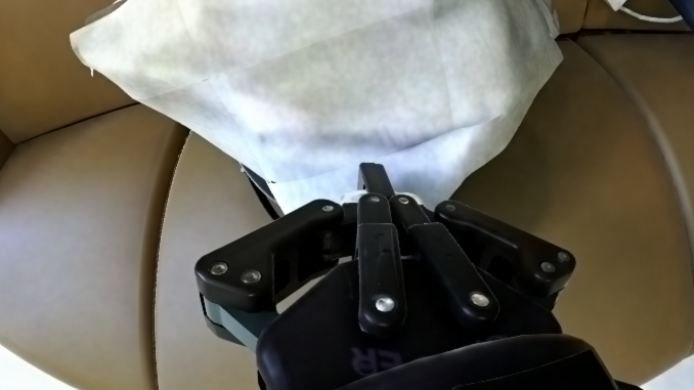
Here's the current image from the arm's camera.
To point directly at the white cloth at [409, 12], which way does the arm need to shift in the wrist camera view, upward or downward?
Up
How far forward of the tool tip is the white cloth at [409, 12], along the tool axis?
0.013 metres
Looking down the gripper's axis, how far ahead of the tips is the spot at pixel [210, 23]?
0.005 metres
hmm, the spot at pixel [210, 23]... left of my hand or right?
Left
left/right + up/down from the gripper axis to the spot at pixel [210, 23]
Left: 0.079 metres, then up: 0.079 metres
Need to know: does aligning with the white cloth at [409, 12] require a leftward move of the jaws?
Nope
